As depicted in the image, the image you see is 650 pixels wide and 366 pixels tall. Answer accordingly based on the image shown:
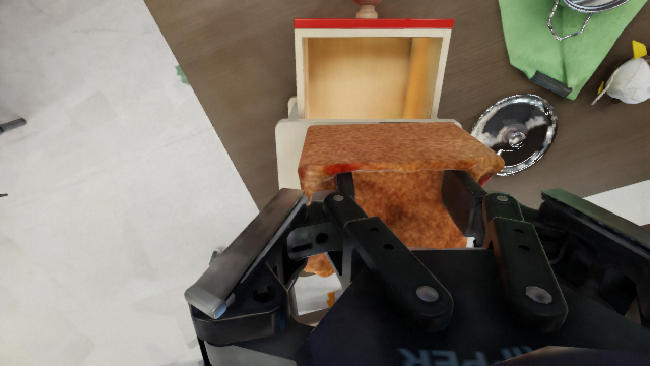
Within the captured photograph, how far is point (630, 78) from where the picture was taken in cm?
29.7

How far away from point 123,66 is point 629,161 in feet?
4.083

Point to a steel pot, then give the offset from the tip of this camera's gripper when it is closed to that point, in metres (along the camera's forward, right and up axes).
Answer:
[596,4], offset (0.110, 0.206, 0.157)

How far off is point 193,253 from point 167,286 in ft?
0.822

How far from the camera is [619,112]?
34.8cm

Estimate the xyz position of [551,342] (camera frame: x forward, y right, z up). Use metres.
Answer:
(0.067, 0.049, -0.034)

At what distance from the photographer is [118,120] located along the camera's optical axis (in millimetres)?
1082

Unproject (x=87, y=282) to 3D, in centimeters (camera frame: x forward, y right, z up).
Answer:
(143.2, -109.3, -45.7)

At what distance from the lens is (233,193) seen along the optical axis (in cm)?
121.1

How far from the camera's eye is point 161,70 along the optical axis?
1.006 m

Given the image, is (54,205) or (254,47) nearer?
(254,47)

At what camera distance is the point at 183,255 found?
1355 millimetres

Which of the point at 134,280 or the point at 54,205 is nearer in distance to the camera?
the point at 54,205

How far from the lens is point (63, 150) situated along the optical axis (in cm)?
113.6

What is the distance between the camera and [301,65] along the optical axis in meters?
0.233

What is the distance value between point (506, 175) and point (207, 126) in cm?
96.8

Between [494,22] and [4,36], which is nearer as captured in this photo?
[494,22]

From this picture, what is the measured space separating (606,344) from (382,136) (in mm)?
135
